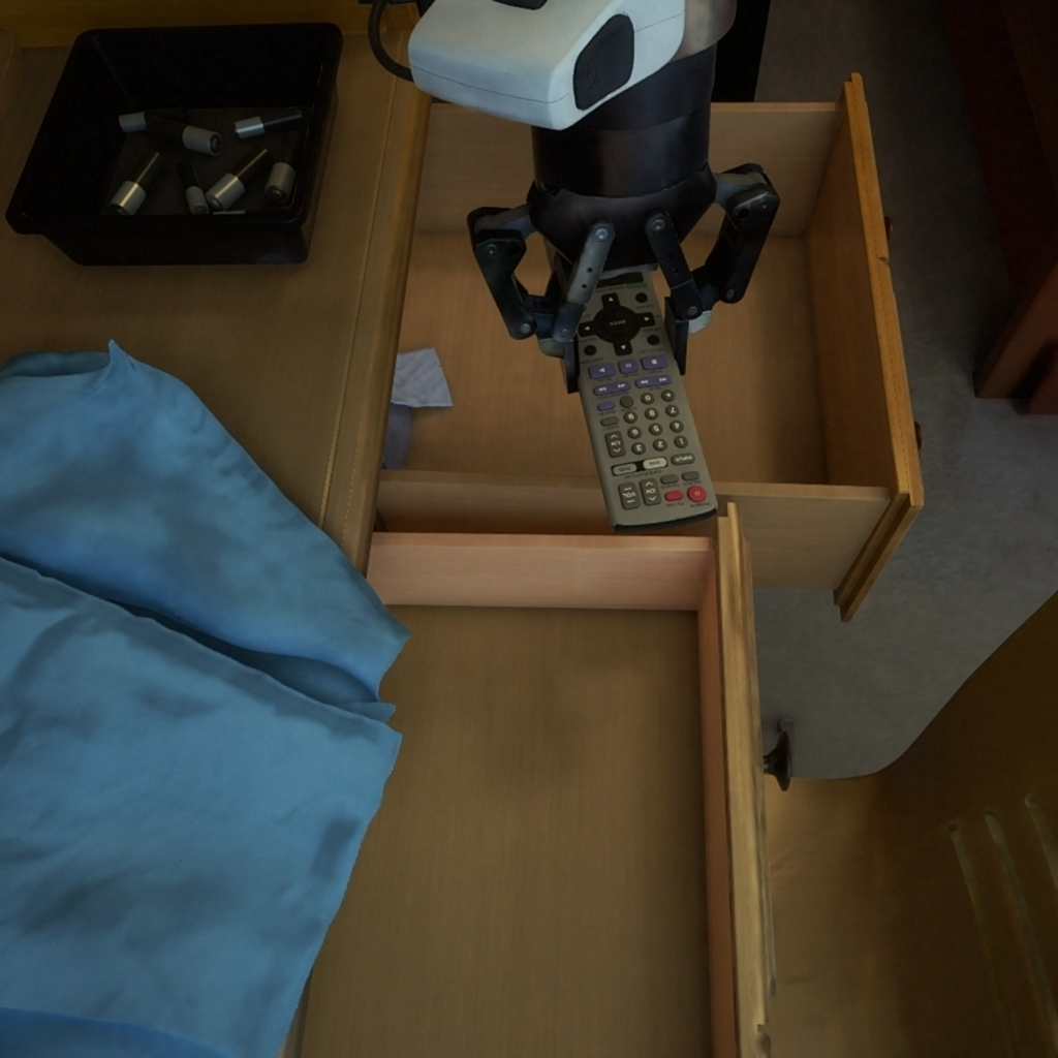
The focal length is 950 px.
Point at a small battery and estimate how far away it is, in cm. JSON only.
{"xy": [290, 119], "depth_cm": 61.6}
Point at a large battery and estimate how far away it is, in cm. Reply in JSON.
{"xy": [289, 167], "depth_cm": 58.8}
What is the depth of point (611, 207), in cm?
41.2
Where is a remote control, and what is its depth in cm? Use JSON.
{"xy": [624, 439], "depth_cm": 46.5}
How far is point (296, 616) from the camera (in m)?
0.44
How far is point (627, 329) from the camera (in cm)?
49.0
